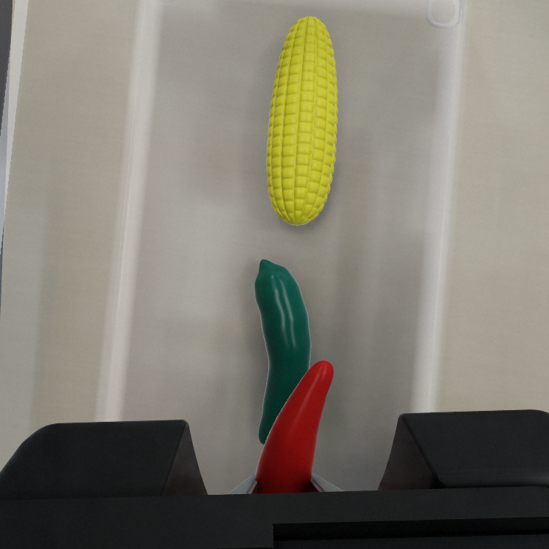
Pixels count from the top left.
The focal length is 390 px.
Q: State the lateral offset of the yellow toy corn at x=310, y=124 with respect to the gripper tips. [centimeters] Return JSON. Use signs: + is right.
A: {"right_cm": 1.3}
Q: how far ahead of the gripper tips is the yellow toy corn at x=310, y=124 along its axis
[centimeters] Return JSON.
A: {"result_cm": 6.3}
